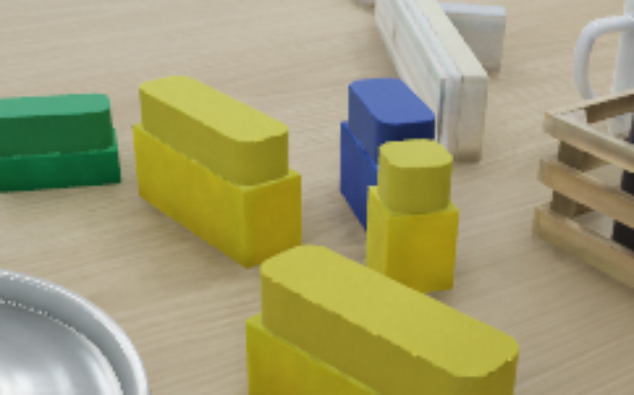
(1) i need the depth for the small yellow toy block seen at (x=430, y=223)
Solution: approx. 414 millimetres
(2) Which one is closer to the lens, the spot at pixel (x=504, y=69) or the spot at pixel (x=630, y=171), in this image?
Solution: the spot at pixel (x=630, y=171)
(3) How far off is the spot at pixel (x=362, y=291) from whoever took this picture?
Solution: approx. 315 millimetres
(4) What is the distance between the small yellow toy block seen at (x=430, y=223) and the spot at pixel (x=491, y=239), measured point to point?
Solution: approx. 69 millimetres
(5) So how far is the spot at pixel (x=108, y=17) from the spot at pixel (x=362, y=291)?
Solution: approx. 536 millimetres
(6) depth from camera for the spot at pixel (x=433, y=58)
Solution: approx. 566 millimetres
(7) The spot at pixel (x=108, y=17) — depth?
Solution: approx. 794 millimetres
